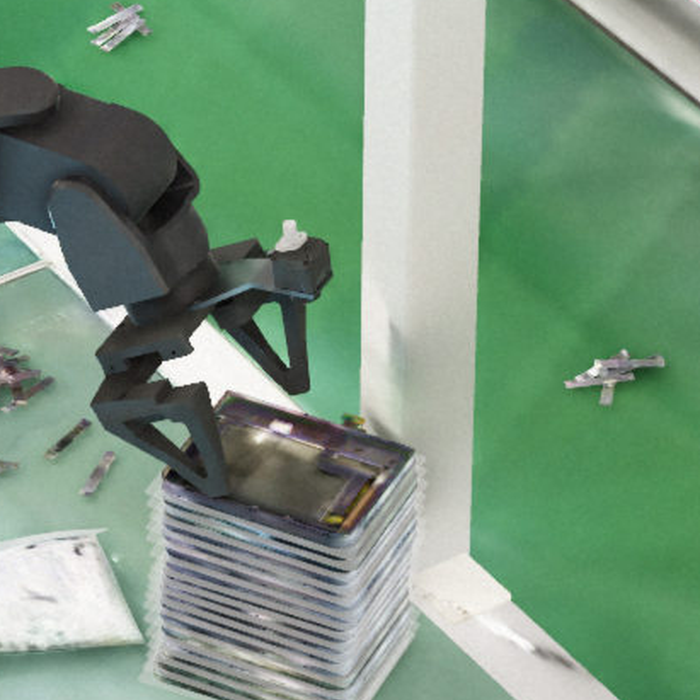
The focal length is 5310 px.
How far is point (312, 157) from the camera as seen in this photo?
11.484ft

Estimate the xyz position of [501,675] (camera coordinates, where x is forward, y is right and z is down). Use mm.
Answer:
(3098, 88, 190)

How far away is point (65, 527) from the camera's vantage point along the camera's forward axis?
3.19m

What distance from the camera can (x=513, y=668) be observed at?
122.13 inches

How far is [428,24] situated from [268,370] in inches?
9.55

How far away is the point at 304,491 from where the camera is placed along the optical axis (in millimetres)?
2993

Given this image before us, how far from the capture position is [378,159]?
118.00 inches

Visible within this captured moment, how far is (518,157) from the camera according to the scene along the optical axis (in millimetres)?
3505

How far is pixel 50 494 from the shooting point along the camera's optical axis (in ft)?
10.56

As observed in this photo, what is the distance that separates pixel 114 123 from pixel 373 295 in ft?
0.70

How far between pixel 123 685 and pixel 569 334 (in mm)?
435

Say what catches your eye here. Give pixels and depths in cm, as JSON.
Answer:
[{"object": "white plastic bag", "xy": [24, 598], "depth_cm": 312.3}, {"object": "upright post", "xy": [435, 394], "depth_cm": 308.5}]

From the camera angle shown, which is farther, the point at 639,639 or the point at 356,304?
the point at 356,304

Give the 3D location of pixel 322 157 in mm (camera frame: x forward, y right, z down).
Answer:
(3501, -18, -127)

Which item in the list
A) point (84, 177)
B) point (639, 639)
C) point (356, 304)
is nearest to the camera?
point (84, 177)

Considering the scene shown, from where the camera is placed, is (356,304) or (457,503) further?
(356,304)

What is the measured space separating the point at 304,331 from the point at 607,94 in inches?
23.73

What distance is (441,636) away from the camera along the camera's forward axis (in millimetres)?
3125
